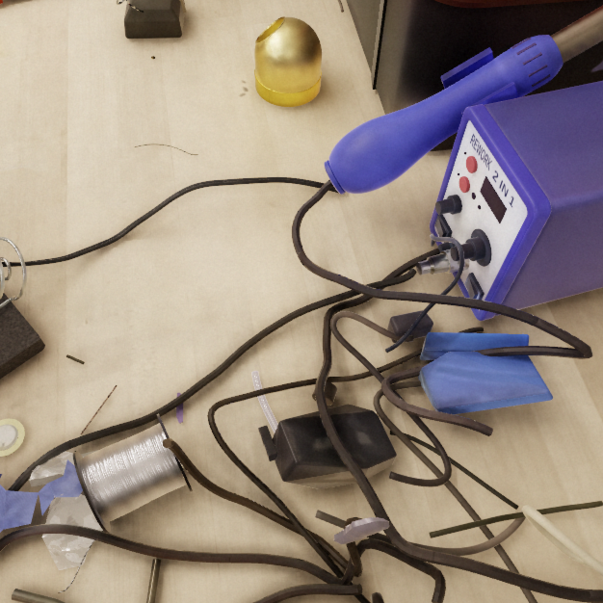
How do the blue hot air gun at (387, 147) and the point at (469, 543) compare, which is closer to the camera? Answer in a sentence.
Of the blue hot air gun at (387, 147) and the point at (469, 543), nearest the camera position is the point at (469, 543).
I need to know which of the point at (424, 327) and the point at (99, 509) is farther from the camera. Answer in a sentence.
Comparing how far the point at (424, 327) and the point at (99, 509) are from the camera, the farther is the point at (424, 327).
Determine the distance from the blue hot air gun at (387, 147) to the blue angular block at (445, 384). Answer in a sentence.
Measured in 3D, the distance from the blue hot air gun at (387, 147) to the blue angular block at (445, 384) is 175 millimeters.
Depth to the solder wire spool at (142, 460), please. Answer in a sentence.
The solder wire spool at (142, 460) lies at roughly 372 millimeters from the camera.
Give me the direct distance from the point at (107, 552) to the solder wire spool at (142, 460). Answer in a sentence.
As the crow flies, the point at (107, 552) to the solder wire spool at (142, 460) is 68 millimeters.
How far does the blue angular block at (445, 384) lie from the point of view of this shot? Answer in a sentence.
The picture puts the blue angular block at (445, 384) at a depth of 424 millimeters.
